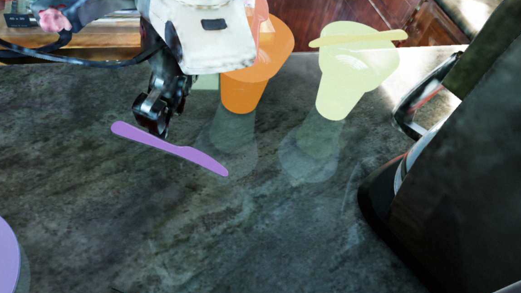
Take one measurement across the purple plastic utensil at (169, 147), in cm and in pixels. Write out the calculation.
Actual size: about 16.7 cm
Edges: (112, 124), (225, 169)
Size in pixels = sqrt((225 - 112)^2 + (169 - 124)^2) = 122 px
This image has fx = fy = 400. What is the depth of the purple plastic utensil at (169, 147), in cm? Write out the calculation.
Depth = focal length * actual size / size in pixels = 400 * 16.7 / 122 = 54.8 cm
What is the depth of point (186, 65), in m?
0.311
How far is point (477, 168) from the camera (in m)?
0.384
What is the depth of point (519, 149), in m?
0.346
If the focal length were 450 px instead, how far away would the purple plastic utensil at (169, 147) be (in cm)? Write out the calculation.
Depth = focal length * actual size / size in pixels = 450 * 16.7 / 122 = 61.6 cm
